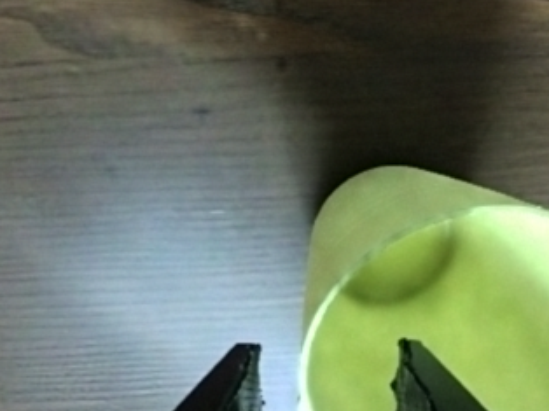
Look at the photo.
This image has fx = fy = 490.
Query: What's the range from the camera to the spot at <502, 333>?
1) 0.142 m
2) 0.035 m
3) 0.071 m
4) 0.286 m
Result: 1) 0.142 m
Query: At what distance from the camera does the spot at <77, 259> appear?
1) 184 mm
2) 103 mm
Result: 1) 184 mm
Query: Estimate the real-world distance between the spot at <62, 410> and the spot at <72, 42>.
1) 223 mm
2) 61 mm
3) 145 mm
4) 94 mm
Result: 3) 145 mm
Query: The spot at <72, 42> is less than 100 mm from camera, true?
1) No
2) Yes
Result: 1) No
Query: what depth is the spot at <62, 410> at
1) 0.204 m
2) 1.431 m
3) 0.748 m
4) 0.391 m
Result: 1) 0.204 m
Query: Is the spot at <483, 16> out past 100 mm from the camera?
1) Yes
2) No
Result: 1) Yes
